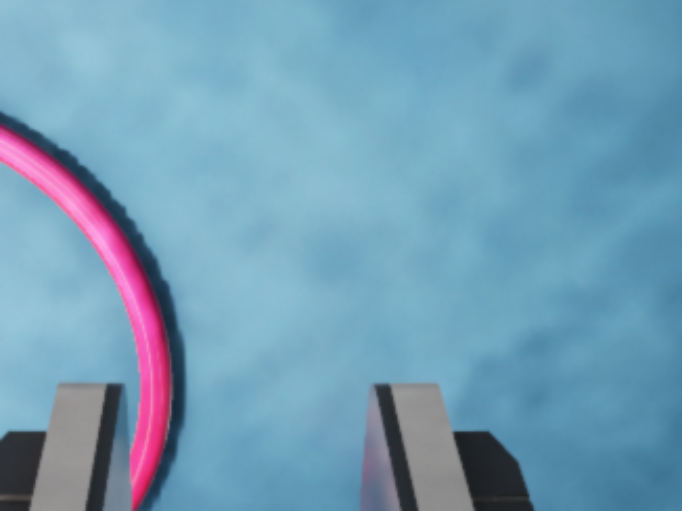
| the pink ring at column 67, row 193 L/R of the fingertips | left |
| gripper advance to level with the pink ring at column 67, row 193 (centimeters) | 11.5 |
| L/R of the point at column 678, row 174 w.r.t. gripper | right |
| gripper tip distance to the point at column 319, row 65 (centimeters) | 12.5 |
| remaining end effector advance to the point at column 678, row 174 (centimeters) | 11.8 |
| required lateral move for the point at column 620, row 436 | right |
